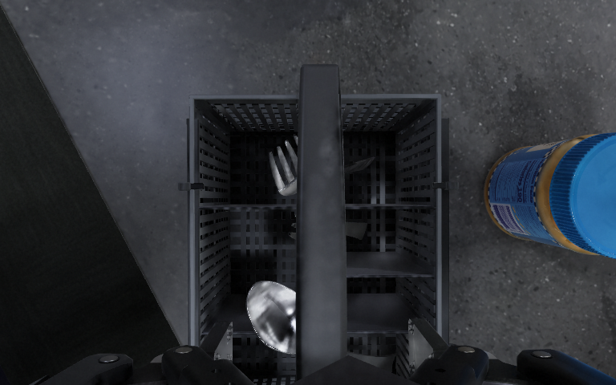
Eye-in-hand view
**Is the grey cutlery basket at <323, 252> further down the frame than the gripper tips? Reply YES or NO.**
NO

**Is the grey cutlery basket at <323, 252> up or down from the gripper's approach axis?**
up

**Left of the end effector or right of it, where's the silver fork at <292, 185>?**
left

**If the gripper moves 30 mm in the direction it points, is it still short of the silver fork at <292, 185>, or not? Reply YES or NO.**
YES

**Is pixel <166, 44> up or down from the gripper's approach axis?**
up

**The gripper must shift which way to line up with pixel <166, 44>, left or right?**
left

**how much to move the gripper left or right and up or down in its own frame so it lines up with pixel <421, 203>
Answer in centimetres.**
right 6.9; up 5.0

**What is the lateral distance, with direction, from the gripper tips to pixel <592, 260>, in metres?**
right 0.229

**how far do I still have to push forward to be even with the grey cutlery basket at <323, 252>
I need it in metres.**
0.006

